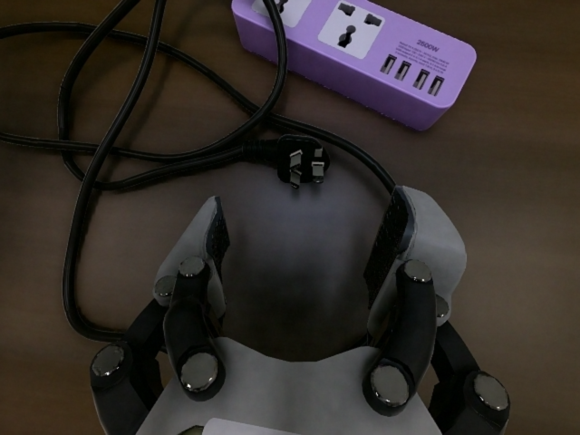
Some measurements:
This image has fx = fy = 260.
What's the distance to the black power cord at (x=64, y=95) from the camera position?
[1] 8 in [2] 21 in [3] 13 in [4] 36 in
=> [1] 8 in
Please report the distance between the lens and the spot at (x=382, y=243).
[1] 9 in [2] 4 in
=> [2] 4 in
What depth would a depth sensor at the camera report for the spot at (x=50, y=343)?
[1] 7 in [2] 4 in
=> [1] 7 in
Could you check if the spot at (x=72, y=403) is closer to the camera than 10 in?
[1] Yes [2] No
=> [1] Yes
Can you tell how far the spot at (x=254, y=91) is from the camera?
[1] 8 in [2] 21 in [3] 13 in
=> [1] 8 in
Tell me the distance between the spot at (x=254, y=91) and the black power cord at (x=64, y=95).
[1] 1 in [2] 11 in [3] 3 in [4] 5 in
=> [4] 5 in
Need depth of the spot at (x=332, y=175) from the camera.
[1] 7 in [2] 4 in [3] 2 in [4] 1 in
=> [1] 7 in
